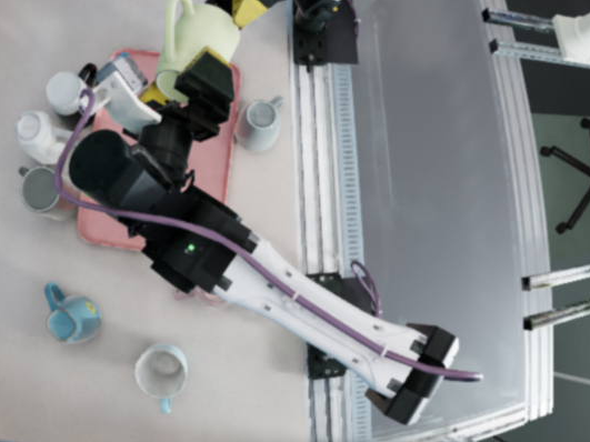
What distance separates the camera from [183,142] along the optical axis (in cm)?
43.1

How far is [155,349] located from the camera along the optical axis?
2.154ft

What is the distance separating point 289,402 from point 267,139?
48.6 centimetres

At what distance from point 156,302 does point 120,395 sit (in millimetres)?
195

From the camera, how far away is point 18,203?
0.73 meters

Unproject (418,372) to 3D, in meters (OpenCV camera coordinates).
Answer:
(0.118, 0.153, 0.410)

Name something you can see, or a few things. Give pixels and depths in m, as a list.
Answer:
- light blue mug (160, 379): 0.724 m
- grey mug (256, 132): 0.725 m
- white mug (43, 127): 0.643 m

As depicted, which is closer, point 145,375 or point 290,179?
point 145,375

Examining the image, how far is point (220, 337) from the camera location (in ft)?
2.55

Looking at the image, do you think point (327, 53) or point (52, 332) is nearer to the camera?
point (52, 332)

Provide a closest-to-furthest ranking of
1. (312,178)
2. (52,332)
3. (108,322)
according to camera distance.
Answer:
(52,332) < (108,322) < (312,178)

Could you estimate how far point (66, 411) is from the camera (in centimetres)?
71.1

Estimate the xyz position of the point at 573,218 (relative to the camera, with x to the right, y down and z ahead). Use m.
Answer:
(1.247, 0.034, 1.719)

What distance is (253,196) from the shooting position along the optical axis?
2.655 ft

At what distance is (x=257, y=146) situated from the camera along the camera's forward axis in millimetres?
774

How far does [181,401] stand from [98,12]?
2.554 ft

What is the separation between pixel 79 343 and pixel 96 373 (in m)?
0.06

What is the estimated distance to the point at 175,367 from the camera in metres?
0.75
